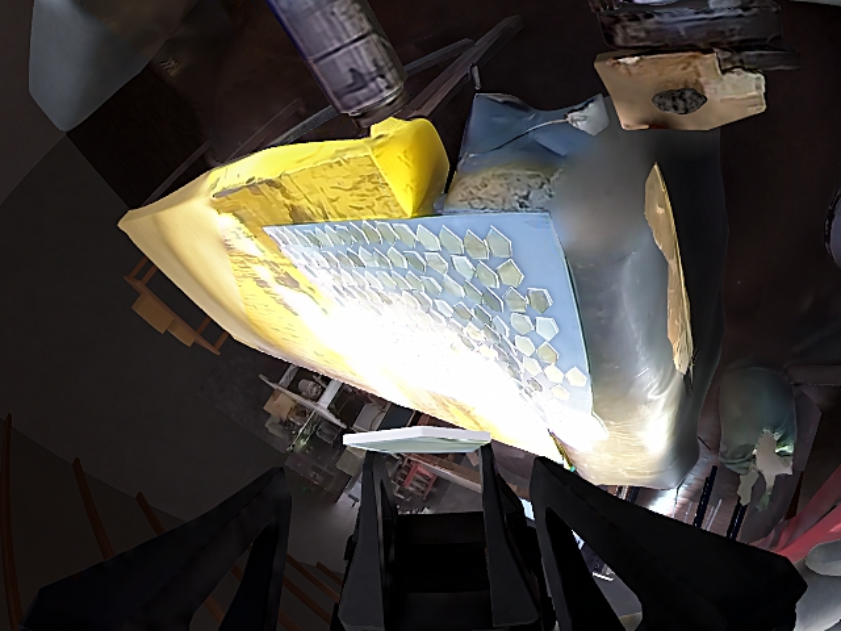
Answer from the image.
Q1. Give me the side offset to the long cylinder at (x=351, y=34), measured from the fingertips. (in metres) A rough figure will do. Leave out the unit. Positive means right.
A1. -0.02

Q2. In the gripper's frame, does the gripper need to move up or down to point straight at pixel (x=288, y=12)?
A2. up

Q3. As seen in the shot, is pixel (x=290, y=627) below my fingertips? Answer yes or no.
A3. yes

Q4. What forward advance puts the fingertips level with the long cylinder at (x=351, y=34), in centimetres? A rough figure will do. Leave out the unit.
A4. 10

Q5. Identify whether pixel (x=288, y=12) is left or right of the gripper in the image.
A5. left

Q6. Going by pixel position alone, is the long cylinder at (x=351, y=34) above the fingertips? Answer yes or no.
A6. yes

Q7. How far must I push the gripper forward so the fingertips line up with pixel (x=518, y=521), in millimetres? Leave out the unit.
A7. 43

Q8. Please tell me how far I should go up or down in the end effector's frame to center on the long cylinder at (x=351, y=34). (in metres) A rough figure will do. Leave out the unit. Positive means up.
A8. 0.14

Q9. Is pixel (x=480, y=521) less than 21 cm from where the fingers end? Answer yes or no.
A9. yes

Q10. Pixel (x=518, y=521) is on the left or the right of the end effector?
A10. right

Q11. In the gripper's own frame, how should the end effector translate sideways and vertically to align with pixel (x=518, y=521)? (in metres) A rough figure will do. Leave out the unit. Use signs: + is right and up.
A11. (0.05, -0.07)

